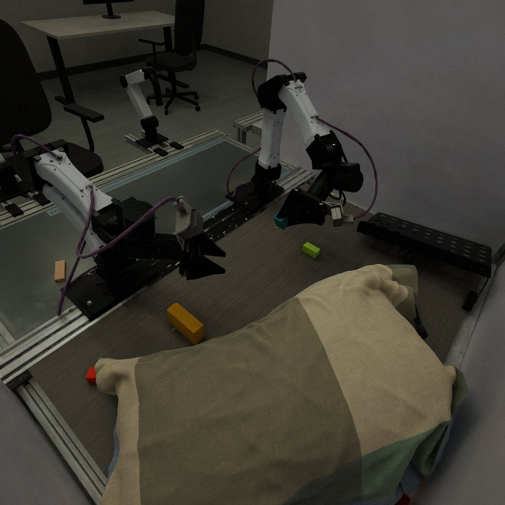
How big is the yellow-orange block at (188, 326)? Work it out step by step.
Physical size: about 11.2 cm
Edges: (168, 307), (202, 338)
Size in the image = sqrt((202 - 168)^2 + (338 - 307)^2) = 46 px
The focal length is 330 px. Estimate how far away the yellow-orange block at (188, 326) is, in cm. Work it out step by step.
Depth = focal length * physical size / size in the image = 330 * 11.2 / 46 = 80.3 cm
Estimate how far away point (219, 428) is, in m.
0.497
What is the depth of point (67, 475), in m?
0.606
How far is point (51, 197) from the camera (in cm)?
76.2
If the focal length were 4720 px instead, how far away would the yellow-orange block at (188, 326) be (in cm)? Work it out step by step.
Depth = focal length * physical size / size in the image = 4720 * 11.2 / 46 = 1149.2 cm
